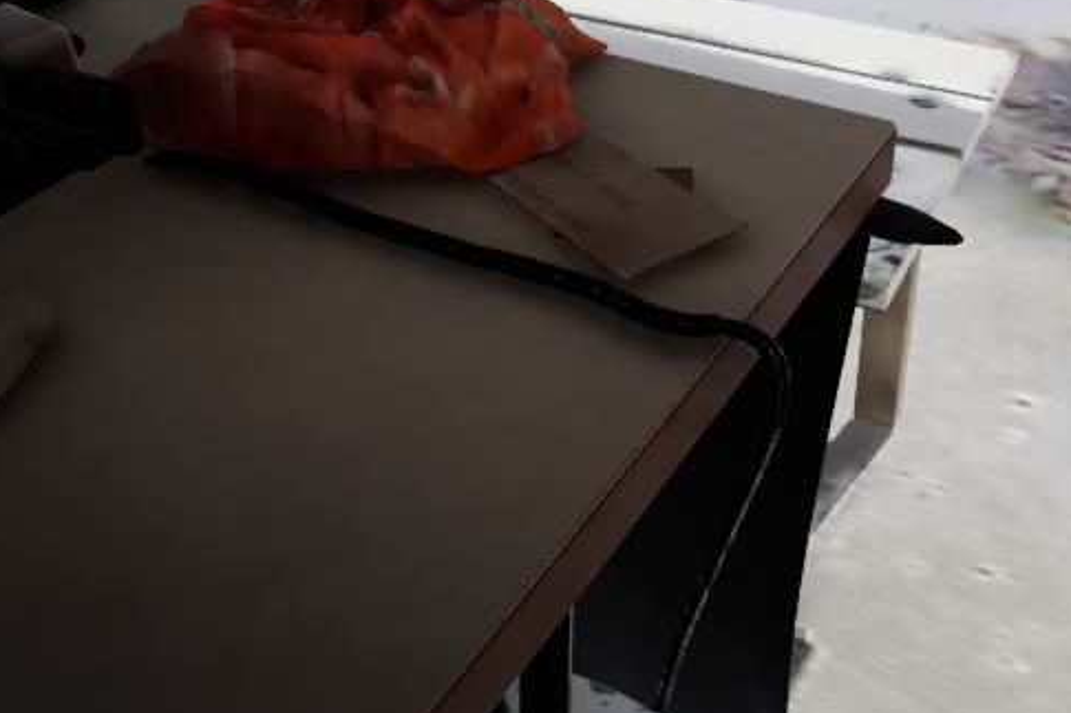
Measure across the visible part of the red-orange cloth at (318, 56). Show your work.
True span ~ 12.2 cm
Edge pixels: (134, 52), (571, 62)
Apparent span = sqrt((571 - 134)**2 + (62 - 52)**2) = 437 px
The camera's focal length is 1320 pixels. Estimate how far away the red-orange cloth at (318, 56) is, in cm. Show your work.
Depth = focal length * true span / apparent span = 1320 * 12.2 / 437 = 36.9 cm
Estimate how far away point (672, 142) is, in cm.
37.2
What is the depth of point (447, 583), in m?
0.245
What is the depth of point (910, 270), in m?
1.394
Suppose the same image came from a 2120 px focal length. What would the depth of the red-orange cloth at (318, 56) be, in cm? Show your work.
Depth = focal length * true span / apparent span = 2120 * 12.2 / 437 = 59.2 cm
